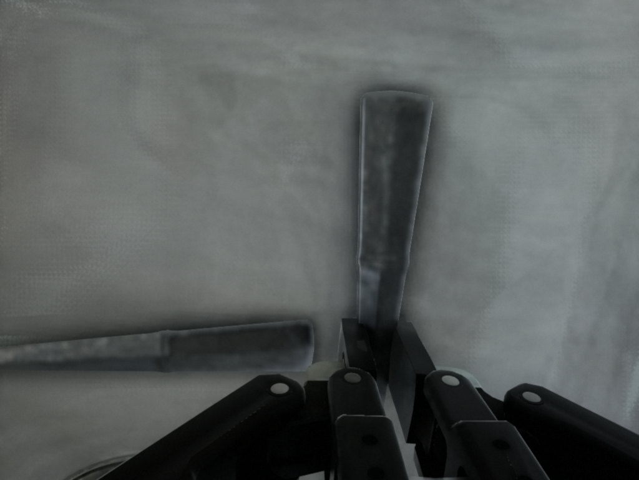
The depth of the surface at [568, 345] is 7 inches.
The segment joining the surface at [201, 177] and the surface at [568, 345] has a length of 6 inches.
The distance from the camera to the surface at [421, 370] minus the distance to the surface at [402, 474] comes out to 2 inches.
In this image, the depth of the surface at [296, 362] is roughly 7 inches.
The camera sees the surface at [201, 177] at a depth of 6 inches.
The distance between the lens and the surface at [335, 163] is 6 inches.
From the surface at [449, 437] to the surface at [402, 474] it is 1 inch.
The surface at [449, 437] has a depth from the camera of 4 inches.
